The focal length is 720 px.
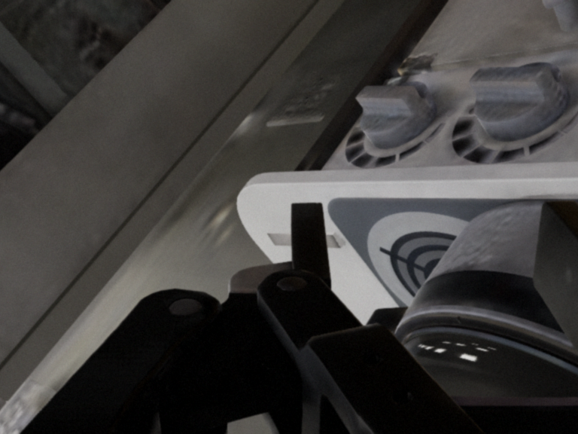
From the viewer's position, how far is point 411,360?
3.66 inches

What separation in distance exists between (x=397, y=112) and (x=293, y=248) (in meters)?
0.239

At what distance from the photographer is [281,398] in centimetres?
12.2

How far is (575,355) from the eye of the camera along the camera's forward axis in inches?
8.72

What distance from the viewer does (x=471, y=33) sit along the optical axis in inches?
16.32

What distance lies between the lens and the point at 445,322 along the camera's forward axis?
0.252 m

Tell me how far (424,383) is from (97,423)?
1.58 inches

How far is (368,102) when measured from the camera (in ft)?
1.241

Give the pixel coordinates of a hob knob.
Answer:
[384,117]

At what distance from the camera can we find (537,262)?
167mm

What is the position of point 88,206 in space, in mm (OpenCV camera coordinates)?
(-188, -10, 671)

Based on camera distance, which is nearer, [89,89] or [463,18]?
[463,18]

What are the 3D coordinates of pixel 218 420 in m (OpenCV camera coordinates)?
(-0.012, 0.034, 0.119)

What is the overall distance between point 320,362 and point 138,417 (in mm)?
25

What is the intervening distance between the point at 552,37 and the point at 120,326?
0.319 m

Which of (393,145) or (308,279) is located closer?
(308,279)

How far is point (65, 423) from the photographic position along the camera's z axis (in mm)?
88

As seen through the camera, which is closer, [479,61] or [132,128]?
[479,61]
